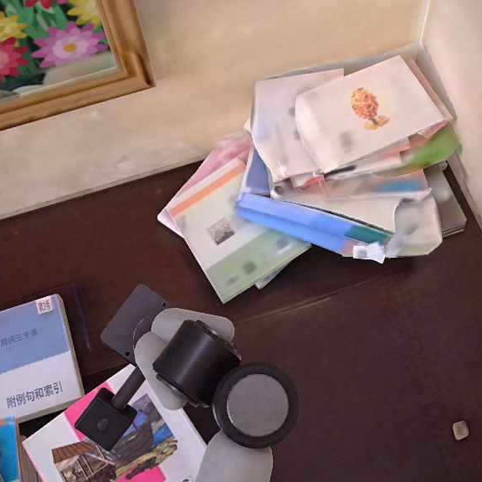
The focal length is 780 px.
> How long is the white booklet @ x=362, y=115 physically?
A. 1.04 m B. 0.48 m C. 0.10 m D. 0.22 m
D.
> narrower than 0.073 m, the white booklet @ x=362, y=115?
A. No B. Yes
A.
